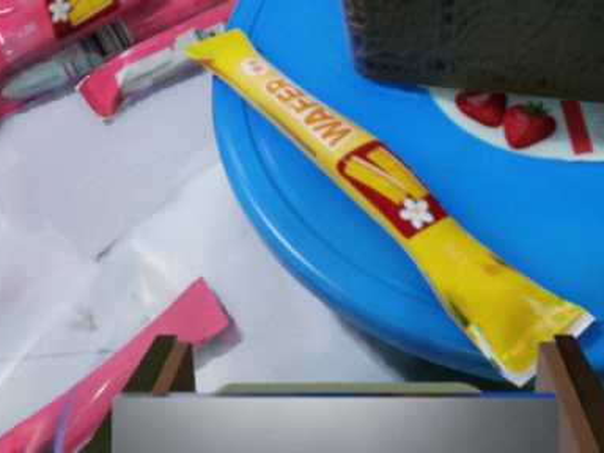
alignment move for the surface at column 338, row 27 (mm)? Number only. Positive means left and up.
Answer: +17, +30
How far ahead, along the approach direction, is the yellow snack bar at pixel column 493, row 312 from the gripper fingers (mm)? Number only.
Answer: 133
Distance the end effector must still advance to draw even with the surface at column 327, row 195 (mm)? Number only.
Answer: 192
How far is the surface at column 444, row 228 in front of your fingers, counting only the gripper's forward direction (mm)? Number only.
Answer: 161
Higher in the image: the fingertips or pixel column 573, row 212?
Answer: Pixel column 573, row 212
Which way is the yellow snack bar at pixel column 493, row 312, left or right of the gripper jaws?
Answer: right
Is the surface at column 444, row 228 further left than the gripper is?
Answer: No
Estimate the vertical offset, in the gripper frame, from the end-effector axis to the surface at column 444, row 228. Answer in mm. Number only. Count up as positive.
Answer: -33
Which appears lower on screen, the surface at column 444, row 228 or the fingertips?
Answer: The fingertips
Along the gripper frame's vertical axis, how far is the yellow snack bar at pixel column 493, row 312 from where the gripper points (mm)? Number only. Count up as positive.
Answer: -55
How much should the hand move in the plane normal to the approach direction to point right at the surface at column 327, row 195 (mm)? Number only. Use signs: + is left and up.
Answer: +19, -30
